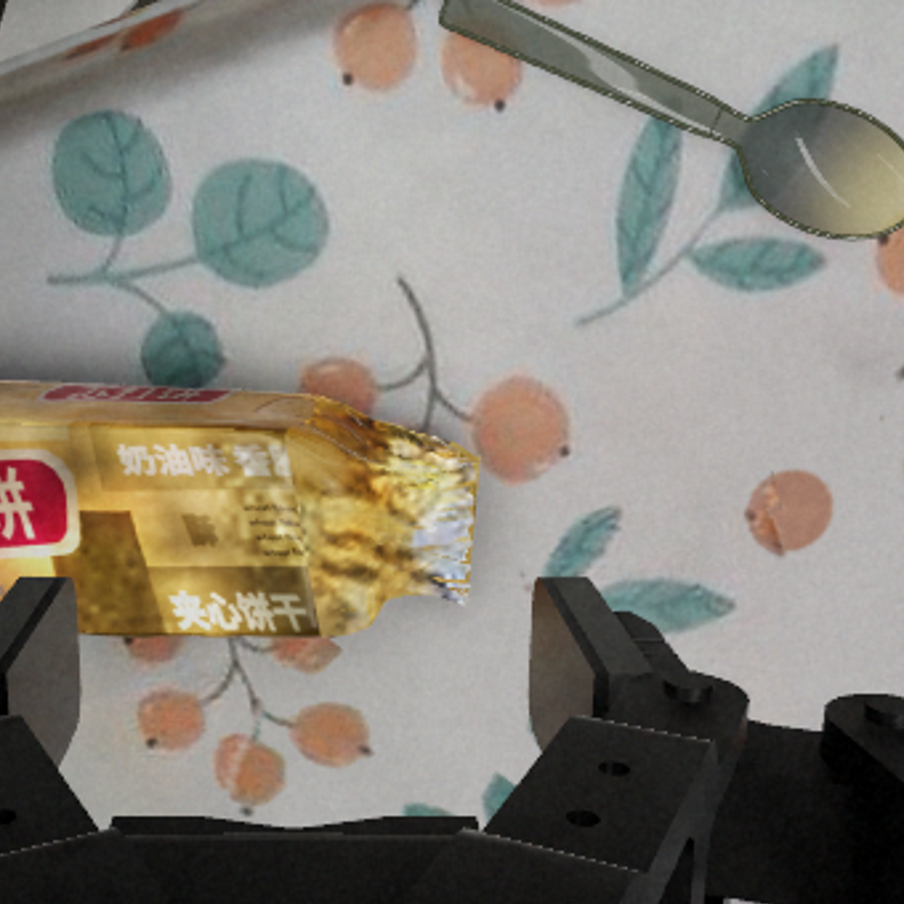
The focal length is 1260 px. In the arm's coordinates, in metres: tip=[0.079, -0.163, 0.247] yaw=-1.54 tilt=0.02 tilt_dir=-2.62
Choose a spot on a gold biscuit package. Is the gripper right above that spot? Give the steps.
Gold biscuit package: at (6, 482)
Going straight down, the gripper lands at: (305, 414)
Error right in the image ≈ -0.072 m
Error up in the image ≈ -0.013 m
Image right, in the arm's axes = (cos(yaw), sin(yaw)) = (cos(-1.54), sin(-1.54)) = (0.031, -1.000)
Image up, in the arm's axes = (-sin(yaw), cos(yaw)) = (1.000, 0.031)
Move = error right * image right + error up * image up = -0.072 * (0.031, -1.000) + (-0.013) * (1.000, 0.031) = (-0.015, 0.072) m
Goal = tip + move = (0.079, -0.163) + (-0.015, 0.072) = (0.064, -0.091) m
Length of the move = sqrt((-0.015)^2 + 0.072^2) = 0.074 m
Lined up (within 0.02 m)? 0.074 >= 0.02, so no
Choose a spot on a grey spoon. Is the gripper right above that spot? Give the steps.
Grey spoon: at (809, 160)
Going straight down, the gripper lands at: (305, 414)
Error right in the image ≈ 0.130 m
Error up in the image ≈ 0.062 m
Image right, in the arm's axes = (cos(yaw), sin(yaw)) = (cos(-1.54), sin(-1.54)) = (0.031, -1.000)
Image up, in the arm's axes = (-sin(yaw), cos(yaw)) = (1.000, 0.031)
Move = error right * image right + error up * image up = 0.130 * (0.031, -1.000) + 0.062 * (1.000, 0.031) = (0.066, -0.128) m
Goal = tip + move = (0.079, -0.163) + (0.066, -0.128) = (0.145, -0.291) m
Length of the move = sqrt(0.066^2 + (-0.128)^2) = 0.144 m
Lined up (within 0.02 m)? 0.144 >= 0.02, so no
